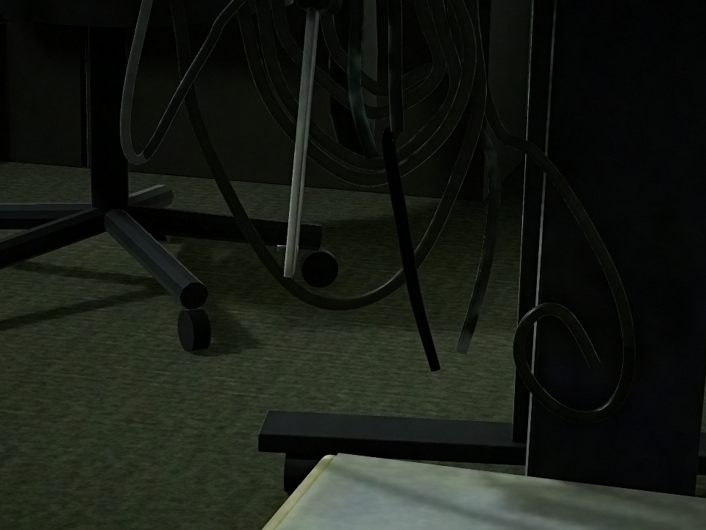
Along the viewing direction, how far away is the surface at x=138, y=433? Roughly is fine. 2.0 meters
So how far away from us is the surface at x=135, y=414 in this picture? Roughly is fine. 2.1 meters
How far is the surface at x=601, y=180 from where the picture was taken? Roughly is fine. 0.8 meters
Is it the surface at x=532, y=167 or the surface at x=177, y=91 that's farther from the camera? the surface at x=532, y=167
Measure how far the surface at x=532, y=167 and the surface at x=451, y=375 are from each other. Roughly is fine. 0.6 meters
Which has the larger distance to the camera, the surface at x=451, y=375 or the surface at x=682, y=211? the surface at x=451, y=375
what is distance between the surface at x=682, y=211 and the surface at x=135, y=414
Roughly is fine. 1.4 meters
